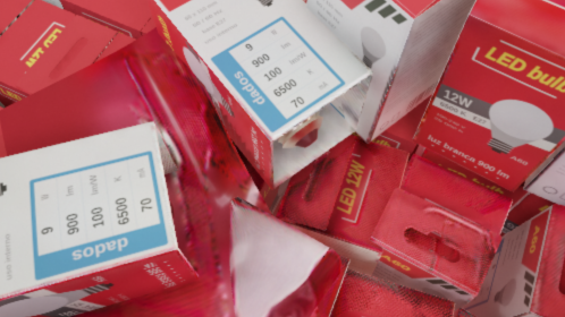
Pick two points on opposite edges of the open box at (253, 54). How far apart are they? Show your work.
Real span ≈ 6.3 cm
Endpoints: (206, 89), (312, 13)
Span in the image = √((312 − 206)² + (89 − 13)²) = 130 px
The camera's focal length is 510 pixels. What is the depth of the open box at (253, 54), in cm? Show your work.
Depth = focal length × real span / span in the image = 510 × 6.3 / 130 = 24.7 cm
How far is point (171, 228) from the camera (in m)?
0.195
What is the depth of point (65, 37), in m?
0.302
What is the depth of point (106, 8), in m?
0.317
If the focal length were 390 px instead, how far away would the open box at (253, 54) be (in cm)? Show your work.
Depth = focal length × real span / span in the image = 390 × 6.3 / 130 = 18.9 cm
